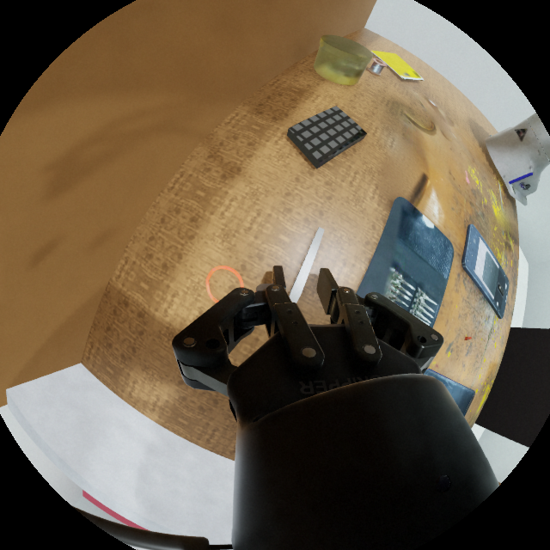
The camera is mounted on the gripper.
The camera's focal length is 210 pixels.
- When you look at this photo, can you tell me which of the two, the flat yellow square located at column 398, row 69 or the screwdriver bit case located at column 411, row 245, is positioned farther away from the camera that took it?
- Looks like the flat yellow square.
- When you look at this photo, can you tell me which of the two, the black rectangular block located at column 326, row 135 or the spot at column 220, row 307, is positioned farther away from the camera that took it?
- Looks like the black rectangular block located at column 326, row 135.
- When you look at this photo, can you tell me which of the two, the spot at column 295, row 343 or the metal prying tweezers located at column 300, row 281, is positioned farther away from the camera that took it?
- Looks like the metal prying tweezers located at column 300, row 281.
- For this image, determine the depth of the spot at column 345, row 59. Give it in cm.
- 17 cm from the camera.
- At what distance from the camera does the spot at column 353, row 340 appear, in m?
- The camera is 0.08 m from the spot at column 353, row 340.
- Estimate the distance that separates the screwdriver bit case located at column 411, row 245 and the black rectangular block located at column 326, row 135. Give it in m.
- Around 0.15 m.
